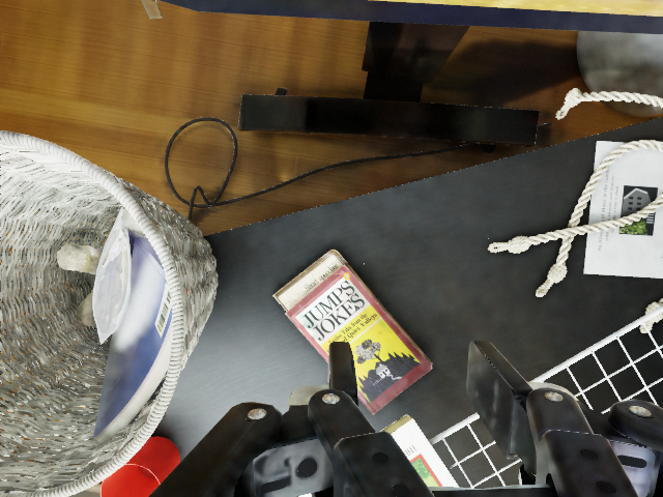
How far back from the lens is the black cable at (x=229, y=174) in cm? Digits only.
104.8
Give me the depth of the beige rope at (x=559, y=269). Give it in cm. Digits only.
59.1
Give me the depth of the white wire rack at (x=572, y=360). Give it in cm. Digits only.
42.7
